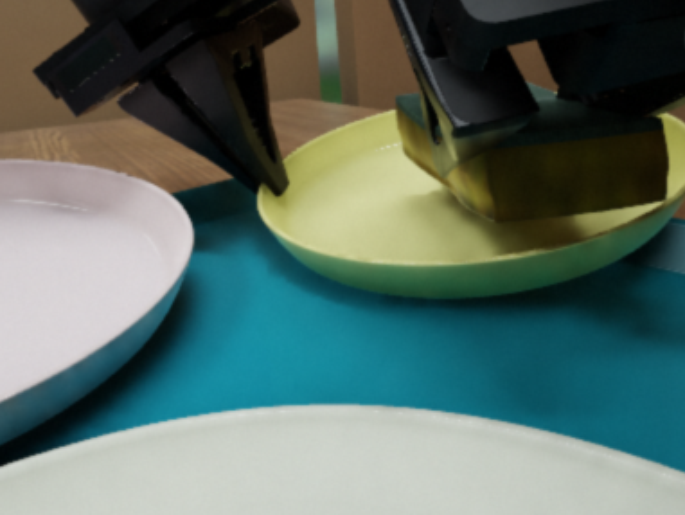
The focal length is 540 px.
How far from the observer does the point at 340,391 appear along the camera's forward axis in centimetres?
14.5

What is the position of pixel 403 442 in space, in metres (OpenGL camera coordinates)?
(0.010, -0.032, -0.093)

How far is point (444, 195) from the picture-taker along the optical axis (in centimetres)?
25.5

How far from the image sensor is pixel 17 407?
121 mm

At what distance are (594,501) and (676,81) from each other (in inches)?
4.99

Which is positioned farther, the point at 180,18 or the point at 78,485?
the point at 180,18

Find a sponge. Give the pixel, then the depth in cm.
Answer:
(515, 177), 15.9 cm

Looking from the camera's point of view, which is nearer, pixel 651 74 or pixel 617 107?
pixel 651 74

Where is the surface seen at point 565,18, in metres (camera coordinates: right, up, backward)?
(0.042, 0.044, -0.102)

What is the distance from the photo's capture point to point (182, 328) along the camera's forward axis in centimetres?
18.2

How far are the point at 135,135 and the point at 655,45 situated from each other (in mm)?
588

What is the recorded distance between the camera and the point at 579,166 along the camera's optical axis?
161 mm

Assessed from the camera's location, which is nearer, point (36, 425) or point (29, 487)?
point (29, 487)

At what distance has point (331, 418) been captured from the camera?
98mm

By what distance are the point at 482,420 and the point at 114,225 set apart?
198 mm

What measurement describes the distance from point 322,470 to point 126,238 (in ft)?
0.538

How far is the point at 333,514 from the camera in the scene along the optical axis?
9.6 centimetres

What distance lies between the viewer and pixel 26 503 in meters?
0.095
